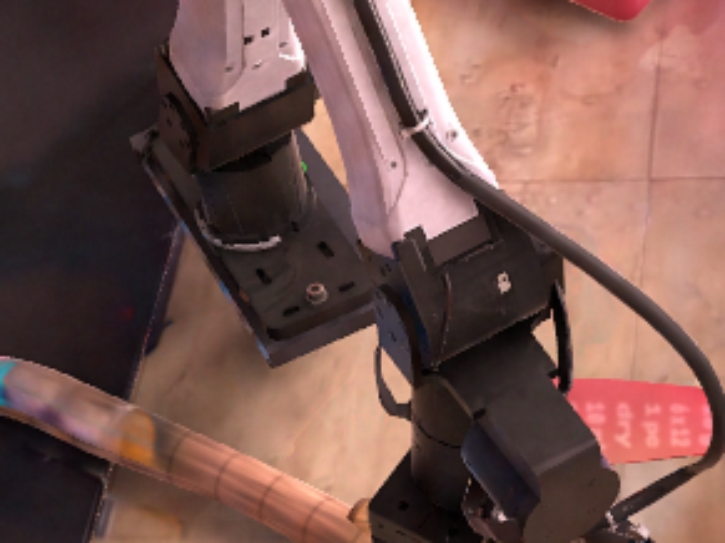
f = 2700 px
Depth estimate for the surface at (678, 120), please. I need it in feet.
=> 5.8ft
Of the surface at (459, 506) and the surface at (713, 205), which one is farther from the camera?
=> The surface at (713, 205)
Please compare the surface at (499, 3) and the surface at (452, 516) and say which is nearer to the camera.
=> The surface at (452, 516)
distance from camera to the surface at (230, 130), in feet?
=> 4.9ft
